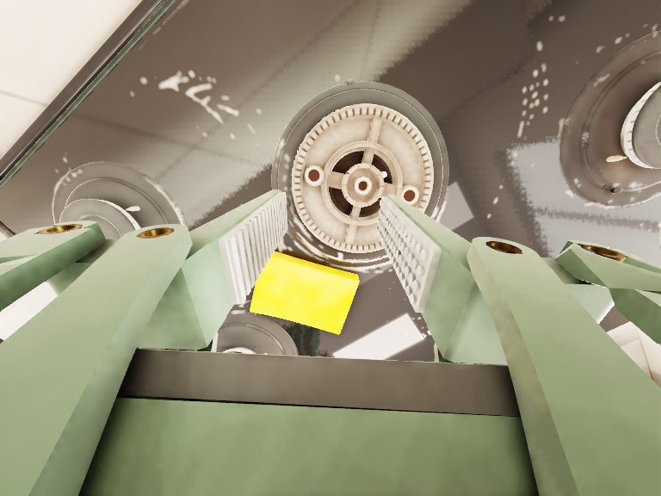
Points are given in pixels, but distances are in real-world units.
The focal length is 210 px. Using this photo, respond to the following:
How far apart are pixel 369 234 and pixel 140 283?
209 mm

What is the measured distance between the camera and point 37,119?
0.21 m

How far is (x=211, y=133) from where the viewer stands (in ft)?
0.71

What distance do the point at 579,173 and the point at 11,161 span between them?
615mm

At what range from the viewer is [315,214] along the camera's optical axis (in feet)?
0.72

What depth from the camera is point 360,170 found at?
0.20 meters

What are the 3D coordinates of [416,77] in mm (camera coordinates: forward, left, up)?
(200, -84, 165)

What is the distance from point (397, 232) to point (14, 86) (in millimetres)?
362

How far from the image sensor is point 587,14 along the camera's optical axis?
18.4 cm

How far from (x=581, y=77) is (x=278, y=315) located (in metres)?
0.40

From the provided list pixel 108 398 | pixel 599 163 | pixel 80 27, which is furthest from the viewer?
pixel 599 163

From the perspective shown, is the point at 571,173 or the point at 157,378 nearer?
the point at 157,378

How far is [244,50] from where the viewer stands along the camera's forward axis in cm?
19.6

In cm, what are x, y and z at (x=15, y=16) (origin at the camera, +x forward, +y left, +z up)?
(15.6, 23.8, 17.5)

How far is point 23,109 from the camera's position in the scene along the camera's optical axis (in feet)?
0.68

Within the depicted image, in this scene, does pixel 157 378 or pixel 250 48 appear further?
pixel 250 48

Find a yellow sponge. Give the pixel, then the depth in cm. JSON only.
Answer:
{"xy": [305, 287], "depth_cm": 24.6}

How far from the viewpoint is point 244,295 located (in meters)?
0.06
